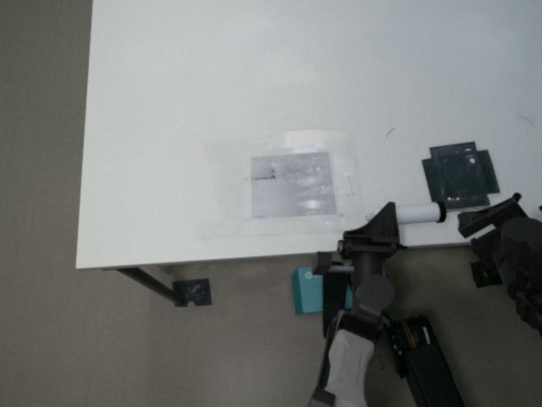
point (x=330, y=200) farther than the air pump near (x=414, y=212) by ... 14.3 cm.
the dark cross-shaped sheet near (x=471, y=181) z-depth ... 107.1 cm.
the clear plastic sheet near (x=251, y=179) distance to camera ... 108.9 cm.
nearer the camera, point (x=77, y=16) or point (x=241, y=388) ... Point (x=241, y=388).
point-to-point distance the dark cross-shaped sheet near (x=471, y=181)–the clear plastic sheet near (x=251, y=179) ... 48.0 cm.
